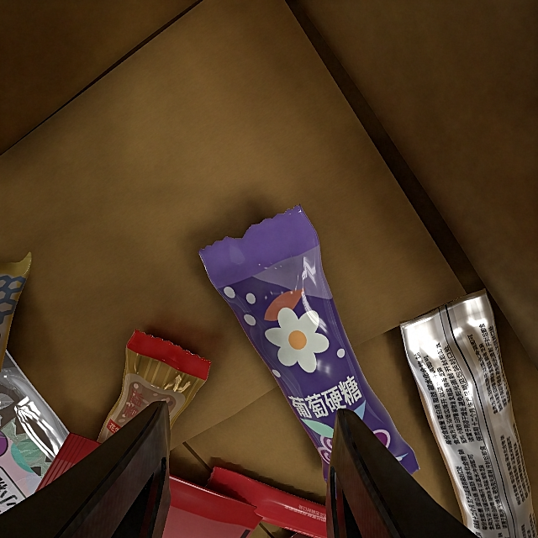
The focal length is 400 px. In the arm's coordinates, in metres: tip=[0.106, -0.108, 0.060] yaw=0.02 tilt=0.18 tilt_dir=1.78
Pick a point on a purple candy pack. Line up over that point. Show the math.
Purple candy pack: pixel (282, 332)
Spot straight below the gripper: (261, 336)
Error right in the picture ≈ 0.007 m
Error up in the picture ≈ 0.013 m
Picture right, in the arm's axes = (cos(yaw), sin(yaw)) = (cos(0.02), sin(0.02)) = (1.000, 0.020)
Picture up, in the arm's axes = (-sin(yaw), cos(yaw)) = (-0.020, 1.000)
Move = error right × picture right + error up × picture up = 0.007 × (1.000, 0.020) + 0.013 × (-0.020, 1.000) = (0.007, 0.013) m
Goal = tip + move = (0.106, -0.108) + (0.007, 0.013) = (0.113, -0.095) m
Distance to move = √(0.007² + 0.013²) = 0.015 m
Lined up before the move (within 0.02 m)? 0.015 < 0.02, so yes
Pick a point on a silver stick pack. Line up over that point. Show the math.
Silver stick pack: pixel (458, 399)
Spot straight below the gripper: (261, 336)
Error right in the picture ≈ 0.072 m
Error up in the picture ≈ -0.017 m
Picture right, in the arm's axes = (cos(yaw), sin(yaw)) = (cos(0.02), sin(0.02)) = (1.000, 0.020)
Picture up, in the arm's axes = (-sin(yaw), cos(yaw)) = (-0.020, 1.000)
Move = error right × picture right + error up × picture up = 0.072 × (1.000, 0.020) + (-0.017) × (-0.020, 1.000) = (0.072, -0.016) m
Goal = tip + move = (0.106, -0.108) + (0.072, -0.016) = (0.178, -0.124) m
Distance to move = √(0.072² + (-0.016)²) = 0.074 m
Lined up before the move (within 0.02 m)? 0.074 ≥ 0.02, so no
